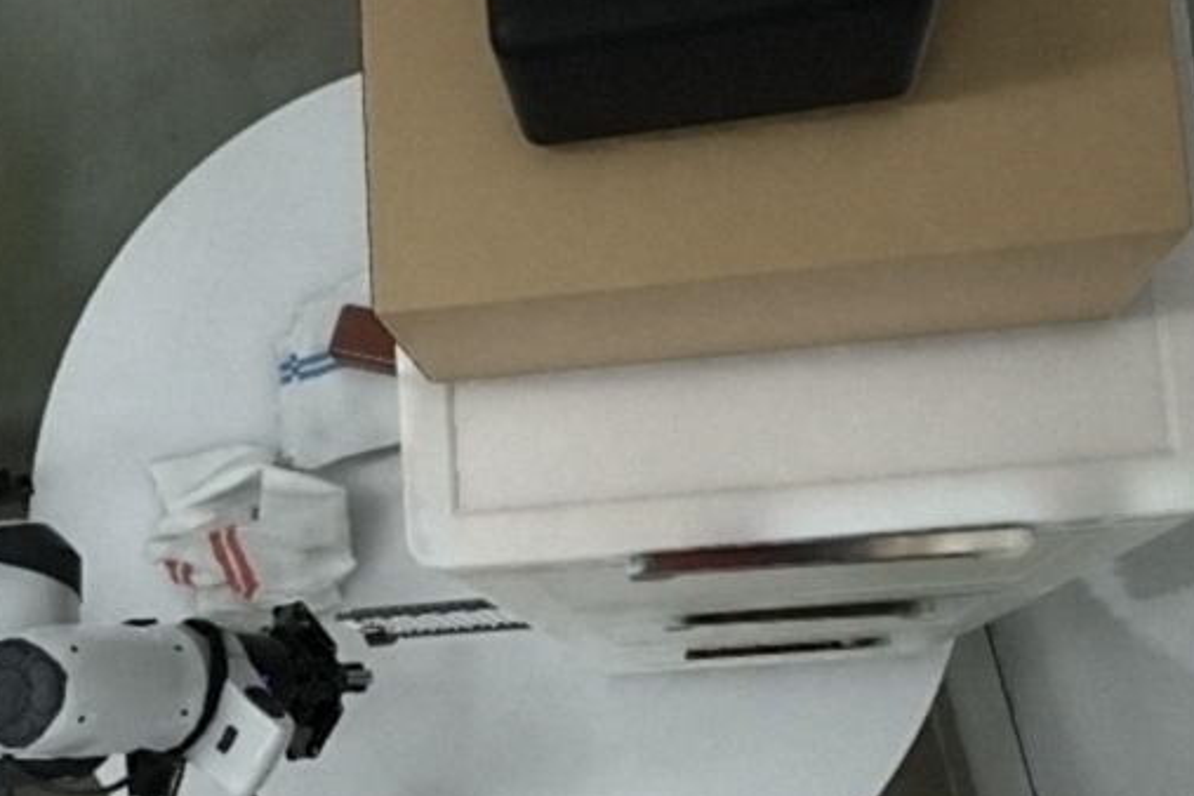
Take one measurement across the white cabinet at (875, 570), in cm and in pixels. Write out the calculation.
Real span ≈ 27.6 cm
Edge pixels: (485, 598), (1120, 554)
Span in the image = sqrt((1120 - 485)^2 + (598 - 554)^2) = 637 px
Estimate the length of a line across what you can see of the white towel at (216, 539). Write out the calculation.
Real span ≈ 18.7 cm
Edge pixels: (141, 548), (348, 525)
Span in the image = sqrt((348 - 141)^2 + (548 - 525)^2) = 208 px
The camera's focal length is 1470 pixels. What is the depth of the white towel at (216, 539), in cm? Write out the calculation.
Depth = focal length * real span / span in the image = 1470 * 18.7 / 208 = 132.2 cm
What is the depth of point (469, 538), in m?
0.563
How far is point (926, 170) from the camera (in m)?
0.447
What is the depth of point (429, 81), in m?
0.482
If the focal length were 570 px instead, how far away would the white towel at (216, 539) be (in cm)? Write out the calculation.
Depth = focal length * real span / span in the image = 570 * 18.7 / 208 = 51.2 cm
